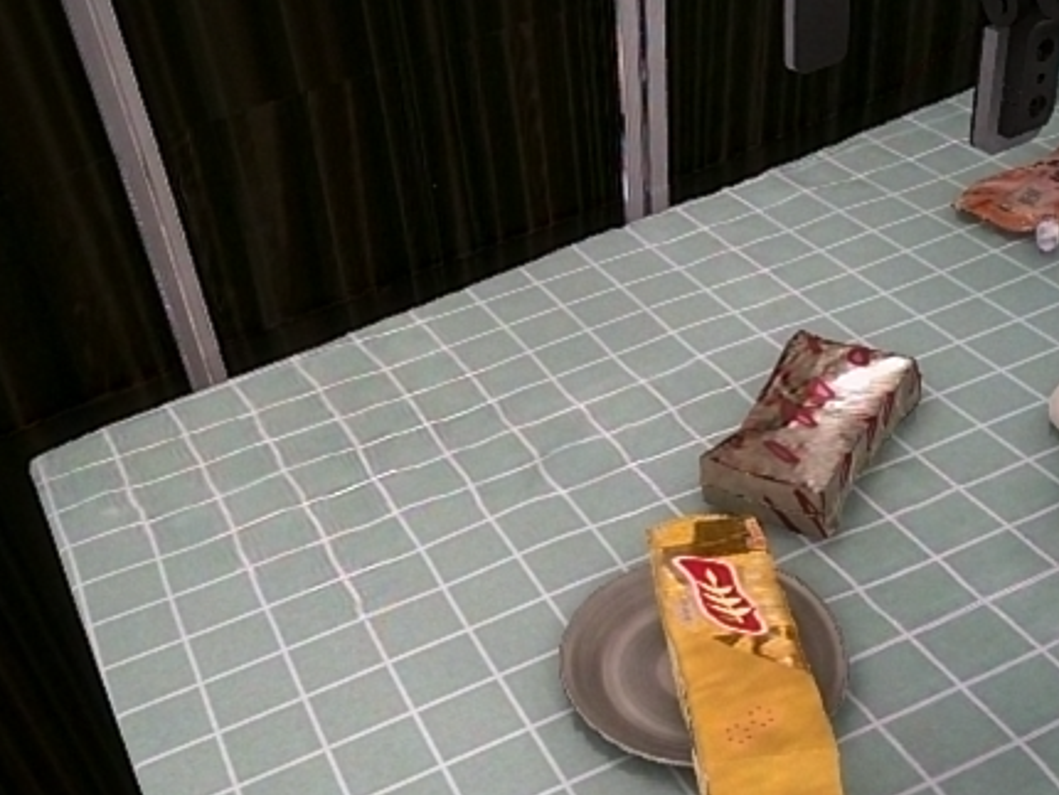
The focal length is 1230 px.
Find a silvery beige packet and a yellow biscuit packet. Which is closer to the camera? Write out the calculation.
Silvery beige packet: at (777, 444), depth ≈ 69.6 cm
Yellow biscuit packet: at (781, 719), depth ≈ 51.6 cm
Compare the depths: 51.6 < 69.6
Closer to the camera: yellow biscuit packet
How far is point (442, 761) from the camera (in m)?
0.596
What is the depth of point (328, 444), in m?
0.806
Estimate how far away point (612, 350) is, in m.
0.844
